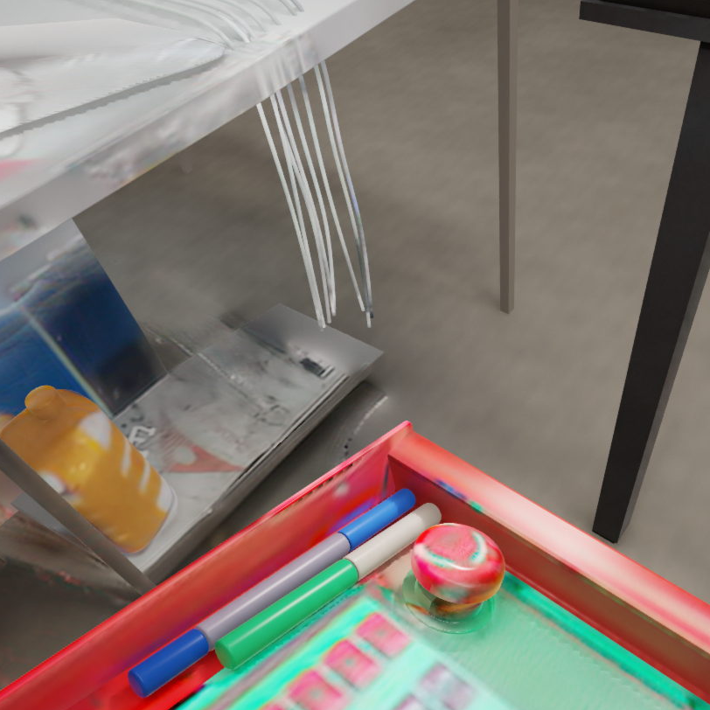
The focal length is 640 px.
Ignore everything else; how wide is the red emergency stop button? 3.6cm
